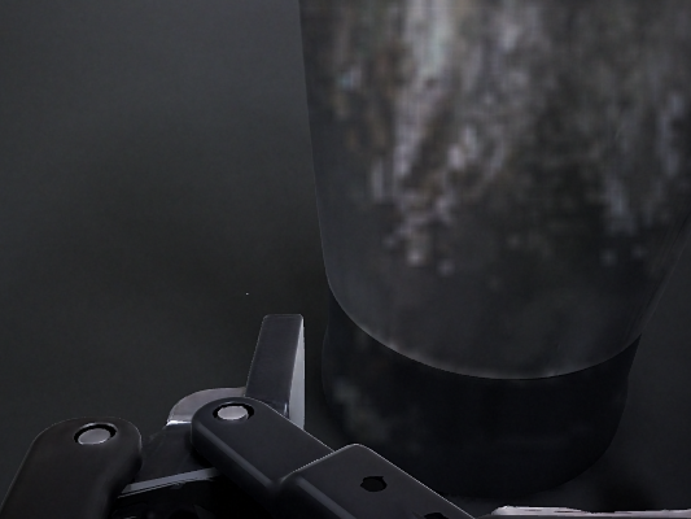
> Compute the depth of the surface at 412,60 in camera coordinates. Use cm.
11.9 cm, roughly.
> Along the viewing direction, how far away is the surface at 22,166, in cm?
Depth: 29.8 cm.
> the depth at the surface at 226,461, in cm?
I'd estimate 10.4 cm.
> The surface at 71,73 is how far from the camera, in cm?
About 36.9 cm from the camera.
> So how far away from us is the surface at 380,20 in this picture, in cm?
Estimated at 11.9 cm.
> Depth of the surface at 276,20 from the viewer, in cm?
Its depth is about 43.3 cm.
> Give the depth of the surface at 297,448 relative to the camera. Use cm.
Estimated at 10.4 cm.
